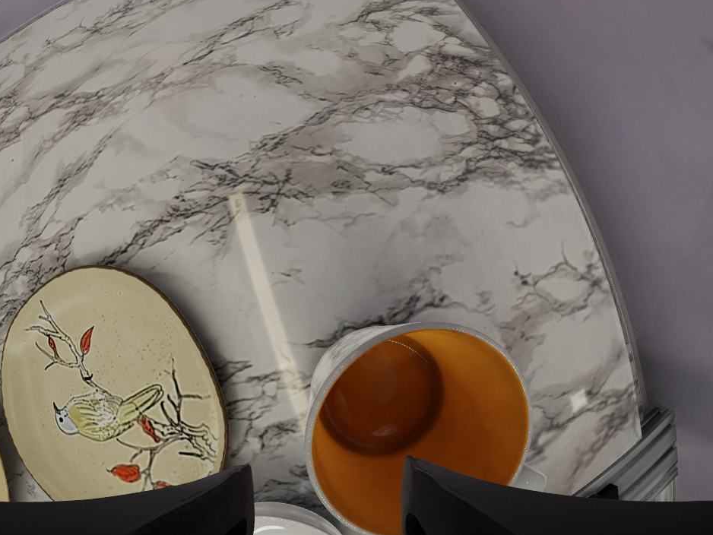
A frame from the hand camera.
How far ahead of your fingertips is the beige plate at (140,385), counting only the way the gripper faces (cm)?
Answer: About 14.5 centimeters.
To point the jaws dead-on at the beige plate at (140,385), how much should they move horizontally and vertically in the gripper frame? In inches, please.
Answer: 4.9 inches left and 1.3 inches down.
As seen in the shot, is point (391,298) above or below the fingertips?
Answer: Above.
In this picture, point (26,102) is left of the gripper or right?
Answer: Left.
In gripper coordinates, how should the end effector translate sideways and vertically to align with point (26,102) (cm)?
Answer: 32.5 centimeters left and 22.3 centimeters up.
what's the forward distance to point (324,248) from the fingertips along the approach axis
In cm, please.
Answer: About 17.5 centimeters.
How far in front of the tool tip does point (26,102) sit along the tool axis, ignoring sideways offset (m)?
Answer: About 0.201 meters.
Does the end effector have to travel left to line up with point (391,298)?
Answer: No.
